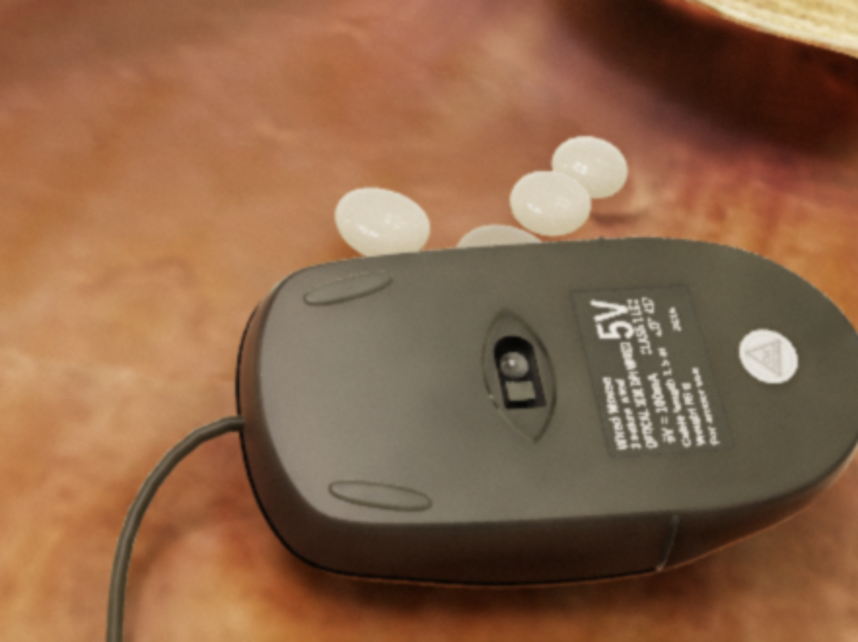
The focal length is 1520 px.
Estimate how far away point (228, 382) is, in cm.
27.5
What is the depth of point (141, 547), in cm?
24.5
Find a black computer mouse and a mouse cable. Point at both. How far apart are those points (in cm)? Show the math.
Black computer mouse: at (384, 463), depth ≈ 23.7 cm
Mouse cable: at (158, 471), depth ≈ 24.2 cm
Difference in the image plane ≈ 3.6 cm
Depth difference = 24.2 − 23.7 = 0.5 cm
Total distance = √(difference in the image plane² + depth difference²) = √(3.6² + 0.5²) = 3.6 cm
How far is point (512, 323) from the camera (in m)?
0.26
